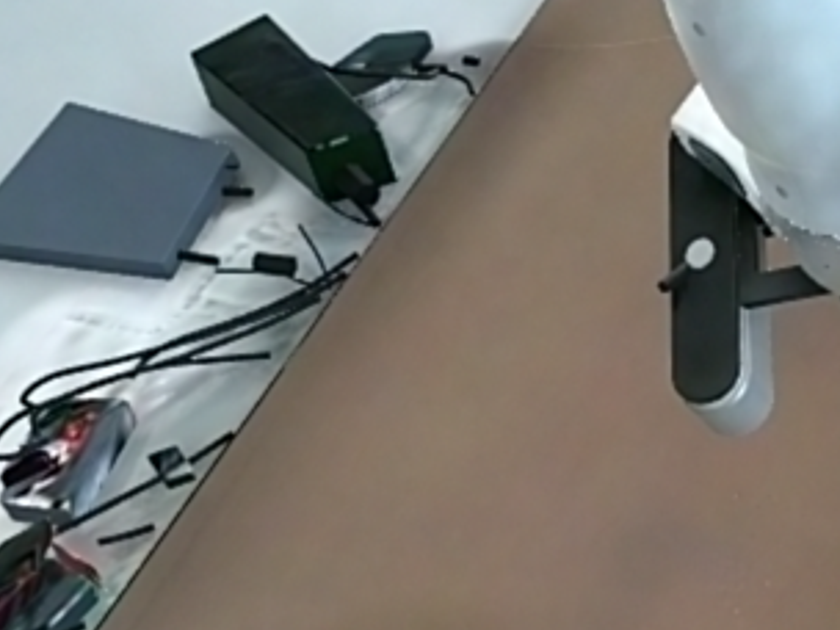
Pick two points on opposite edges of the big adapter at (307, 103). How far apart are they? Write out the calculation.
Actual span ≈ 8.1 cm
Edge pixels: (262, 148), (334, 77)
Span in pixels = sqrt((334 - 262)^2 + (148 - 77)^2) = 101 px
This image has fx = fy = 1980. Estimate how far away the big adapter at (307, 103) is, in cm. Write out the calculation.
Depth = focal length * actual span / span in pixels = 1980 * 8.1 / 101 = 158.8 cm
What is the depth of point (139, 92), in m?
1.653
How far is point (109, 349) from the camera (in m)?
1.429
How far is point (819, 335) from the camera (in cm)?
131.5
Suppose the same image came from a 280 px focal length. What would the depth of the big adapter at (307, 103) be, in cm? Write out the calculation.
Depth = focal length * actual span / span in pixels = 280 * 8.1 / 101 = 22.5 cm
